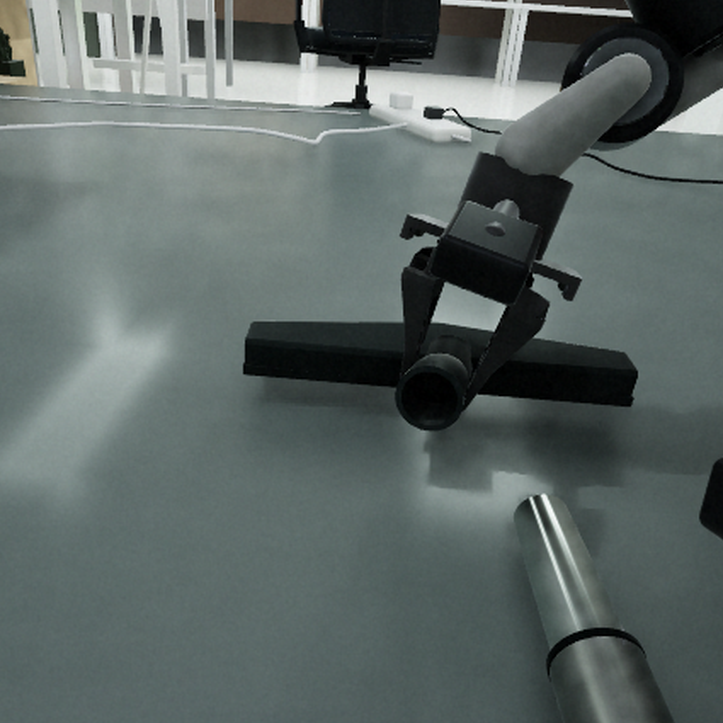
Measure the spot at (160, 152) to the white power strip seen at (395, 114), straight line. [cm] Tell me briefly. About 59.2 cm, straight-line.
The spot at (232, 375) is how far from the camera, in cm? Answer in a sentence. The spot at (232, 375) sits about 50.8 cm away.
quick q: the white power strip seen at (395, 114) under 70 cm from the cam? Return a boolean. False
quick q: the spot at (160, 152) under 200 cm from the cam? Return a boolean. True
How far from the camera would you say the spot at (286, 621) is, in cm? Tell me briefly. Roughly 31.5 cm.
